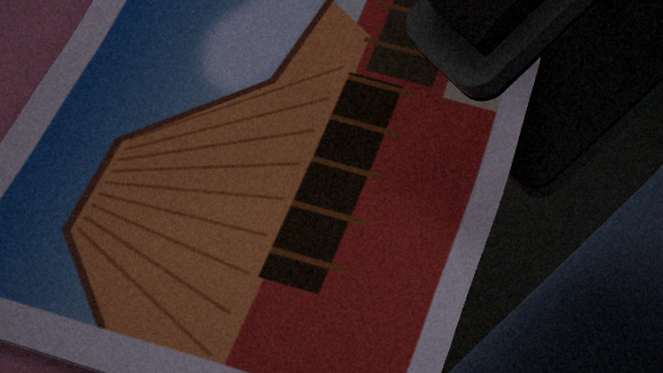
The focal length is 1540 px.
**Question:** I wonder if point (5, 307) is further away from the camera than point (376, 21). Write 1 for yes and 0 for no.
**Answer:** 0

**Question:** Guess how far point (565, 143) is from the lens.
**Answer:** 31.2cm

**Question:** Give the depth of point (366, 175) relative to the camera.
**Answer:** 29.4cm

